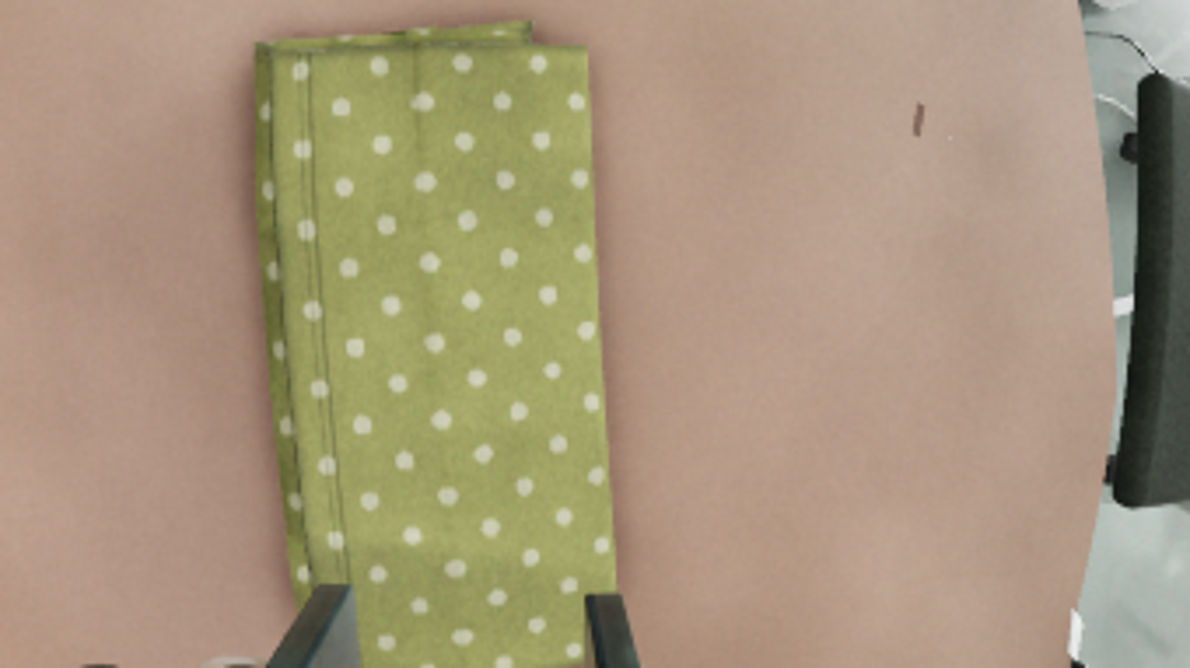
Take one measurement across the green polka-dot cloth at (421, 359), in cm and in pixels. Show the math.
Real size ≈ 15.5 cm
Opposite edges: (269, 368), (601, 350)
Size in pixels = √((601 - 269)² + (368 - 350)²) = 332 px
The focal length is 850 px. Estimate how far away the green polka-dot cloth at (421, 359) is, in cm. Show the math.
Distance from the camera = focal length · real size / size in pixels = 850 · 15.5 / 332 = 39.7 cm
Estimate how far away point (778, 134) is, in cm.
42.9
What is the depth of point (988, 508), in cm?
45.7
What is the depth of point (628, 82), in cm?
41.4
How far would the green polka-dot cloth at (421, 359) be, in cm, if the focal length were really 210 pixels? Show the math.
Distance from the camera = focal length · real size / size in pixels = 210 · 15.5 / 332 = 9.8 cm
